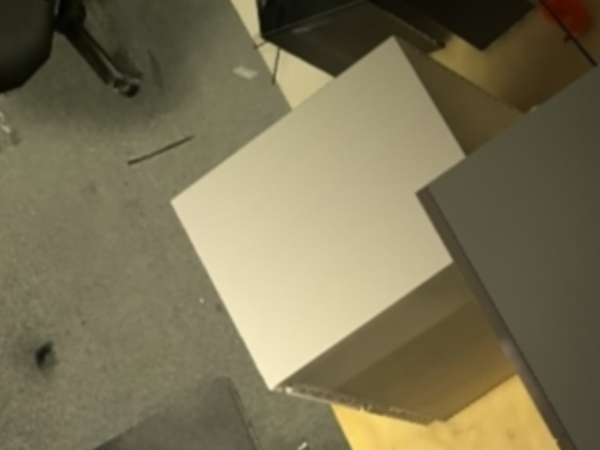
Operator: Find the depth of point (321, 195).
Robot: 3.48 meters
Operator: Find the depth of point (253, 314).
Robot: 3.50 meters
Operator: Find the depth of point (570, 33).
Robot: 4.13 meters
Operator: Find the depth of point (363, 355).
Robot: 3.53 meters
